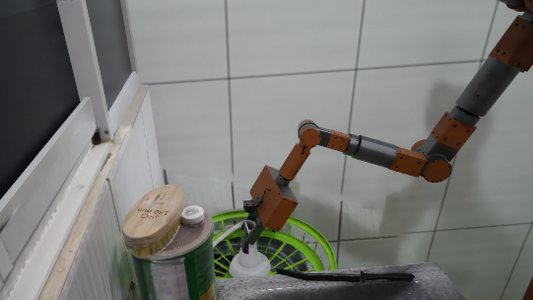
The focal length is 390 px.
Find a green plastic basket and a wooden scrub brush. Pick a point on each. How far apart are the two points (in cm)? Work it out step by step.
Green plastic basket: at (307, 228), depth ≈ 113.1 cm
Wooden scrub brush: at (166, 212), depth ≈ 53.9 cm
Gap in the image plane ≈ 34.9 cm
Depth gap = 113.1 − 53.9 = 59.2 cm
Total distance = √(gap in the image plane² + depth gap²) = √(34.9² + 59.2²) = 68.7 cm
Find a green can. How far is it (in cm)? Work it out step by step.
Location: (186, 279)
Edge pixels: (139, 294), (215, 281)
Span in the image = √((215 − 139)² + (294 − 281)²) = 77 px
Real span ≈ 12.0 cm
Distance from the camera = focal length × real span ÷ span in the image = 390 × 12.0 ÷ 77 = 60.8 cm
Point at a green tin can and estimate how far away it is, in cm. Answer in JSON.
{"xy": [190, 244], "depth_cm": 54.4}
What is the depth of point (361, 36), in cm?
99.4
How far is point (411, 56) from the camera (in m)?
1.027
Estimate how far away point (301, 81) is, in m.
1.043
